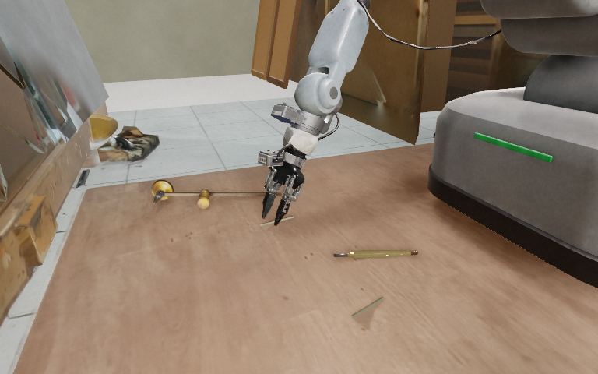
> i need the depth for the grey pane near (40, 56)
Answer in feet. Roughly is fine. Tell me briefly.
Approximately 4 ft.
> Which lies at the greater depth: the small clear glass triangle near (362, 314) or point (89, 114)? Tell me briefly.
Probably point (89, 114).
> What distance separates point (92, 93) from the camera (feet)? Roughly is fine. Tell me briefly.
I'd say 5 ft.
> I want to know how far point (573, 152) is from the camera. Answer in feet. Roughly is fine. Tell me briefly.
It's roughly 2 ft from the lens.
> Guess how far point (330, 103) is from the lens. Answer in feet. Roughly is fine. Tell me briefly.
The depth is 3 ft.
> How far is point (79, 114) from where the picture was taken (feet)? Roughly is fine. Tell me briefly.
It's 5 ft away.
